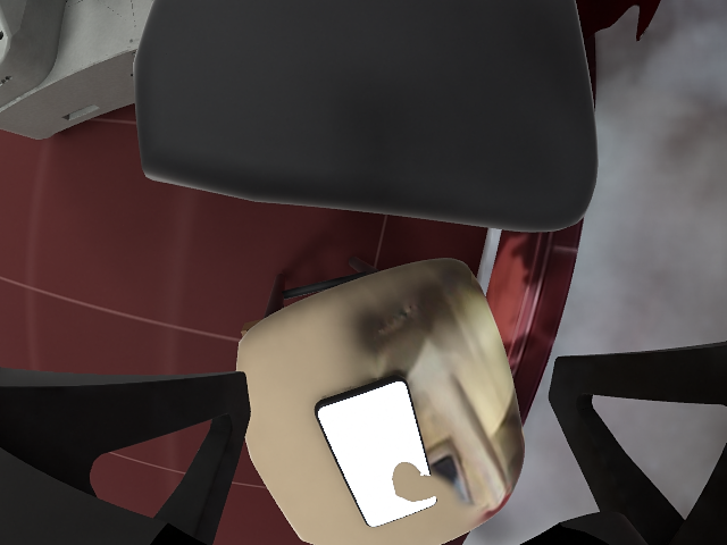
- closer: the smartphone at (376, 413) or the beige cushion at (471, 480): the smartphone
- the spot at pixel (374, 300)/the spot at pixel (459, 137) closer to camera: the spot at pixel (459, 137)
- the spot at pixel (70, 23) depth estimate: 28.2cm
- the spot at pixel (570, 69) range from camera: 23.4cm
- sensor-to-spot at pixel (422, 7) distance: 19.9cm
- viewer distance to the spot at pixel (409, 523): 28.1cm
